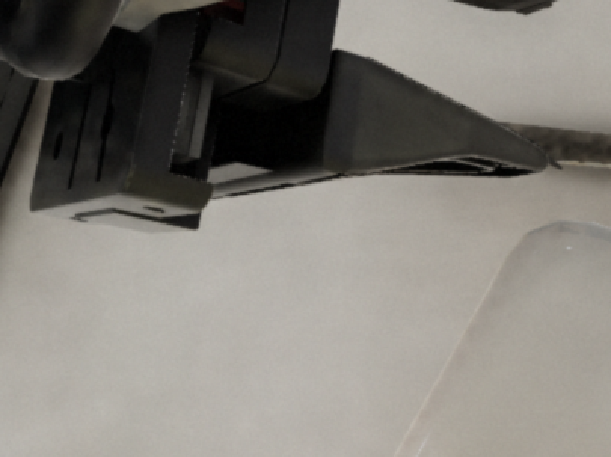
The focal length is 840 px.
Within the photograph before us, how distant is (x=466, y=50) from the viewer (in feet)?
0.820

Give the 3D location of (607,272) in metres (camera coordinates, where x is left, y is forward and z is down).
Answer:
(-0.048, 0.134, 0.007)

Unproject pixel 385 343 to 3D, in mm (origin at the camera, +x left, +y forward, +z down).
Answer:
(-24, 249, 34)

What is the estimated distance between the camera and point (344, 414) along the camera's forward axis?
0.825ft

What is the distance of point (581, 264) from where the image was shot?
0.446ft

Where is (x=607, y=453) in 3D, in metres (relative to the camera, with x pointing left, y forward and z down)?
(-0.047, 0.131, 0.035)

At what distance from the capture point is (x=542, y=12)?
24.2 centimetres

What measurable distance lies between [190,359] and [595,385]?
6.59 inches

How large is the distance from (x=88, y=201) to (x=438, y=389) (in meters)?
0.067

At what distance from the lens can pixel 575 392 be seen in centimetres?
13.4

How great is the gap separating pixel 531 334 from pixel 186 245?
0.542 ft

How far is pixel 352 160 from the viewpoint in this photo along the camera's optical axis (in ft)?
0.431

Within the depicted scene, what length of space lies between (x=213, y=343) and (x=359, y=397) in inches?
2.10

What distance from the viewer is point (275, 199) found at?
271 millimetres

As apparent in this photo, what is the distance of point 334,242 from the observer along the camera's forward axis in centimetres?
26.0

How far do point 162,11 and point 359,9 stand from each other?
164 mm

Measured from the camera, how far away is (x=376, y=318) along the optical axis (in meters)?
0.251
